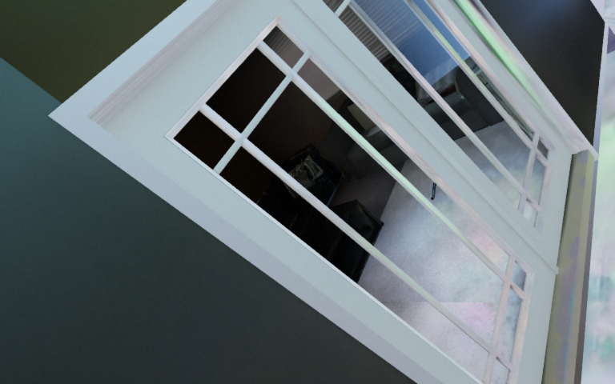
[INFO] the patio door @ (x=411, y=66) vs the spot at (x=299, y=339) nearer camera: The spot at (x=299, y=339)
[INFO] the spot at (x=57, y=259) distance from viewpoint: 784 millimetres
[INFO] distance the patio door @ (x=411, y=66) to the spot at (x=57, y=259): 1574 millimetres
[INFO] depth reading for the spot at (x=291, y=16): 1417 millimetres
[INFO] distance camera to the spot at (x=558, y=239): 2096 millimetres
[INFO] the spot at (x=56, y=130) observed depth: 838 millimetres
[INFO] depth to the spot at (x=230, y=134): 1188 millimetres
